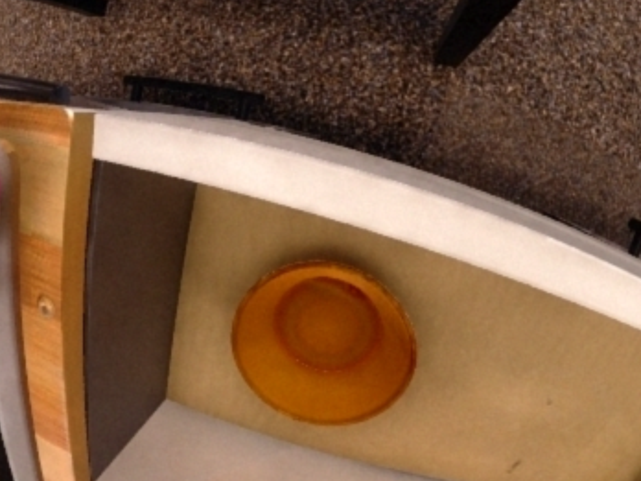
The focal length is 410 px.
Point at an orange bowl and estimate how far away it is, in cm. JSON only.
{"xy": [317, 358], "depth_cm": 19.9}
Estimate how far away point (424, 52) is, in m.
0.493
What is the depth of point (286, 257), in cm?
18.8
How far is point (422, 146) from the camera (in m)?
0.540
